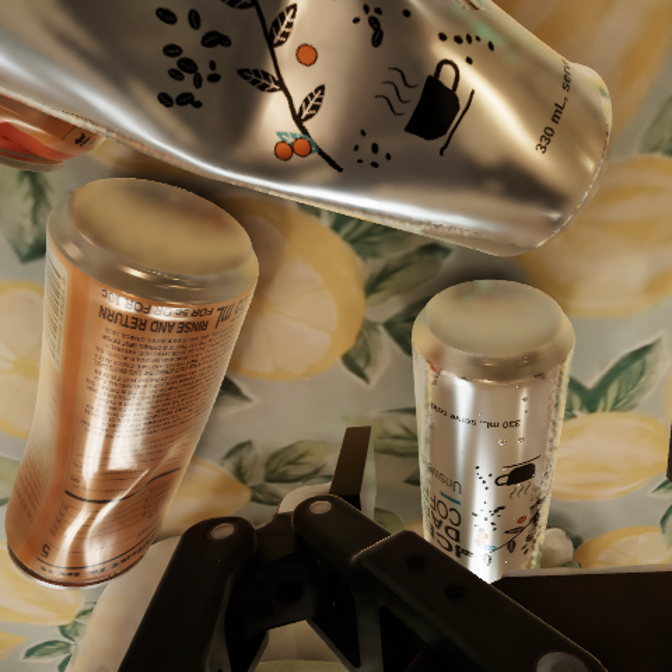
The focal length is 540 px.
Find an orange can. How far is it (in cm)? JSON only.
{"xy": [88, 448], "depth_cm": 16.6}
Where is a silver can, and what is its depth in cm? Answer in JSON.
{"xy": [486, 492], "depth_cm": 19.8}
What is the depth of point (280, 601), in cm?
10.5
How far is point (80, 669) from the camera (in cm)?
23.7
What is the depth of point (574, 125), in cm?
12.6
